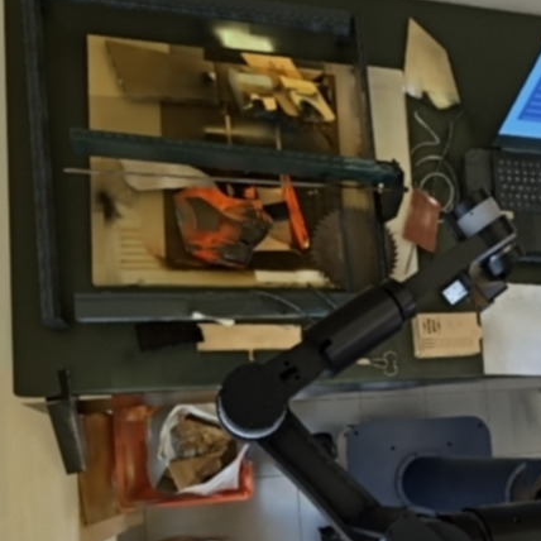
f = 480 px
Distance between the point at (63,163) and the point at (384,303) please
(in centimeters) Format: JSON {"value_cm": 72.5}
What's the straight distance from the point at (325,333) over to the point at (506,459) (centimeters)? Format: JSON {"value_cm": 62.5}
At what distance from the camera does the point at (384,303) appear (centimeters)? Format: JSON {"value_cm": 54.5}
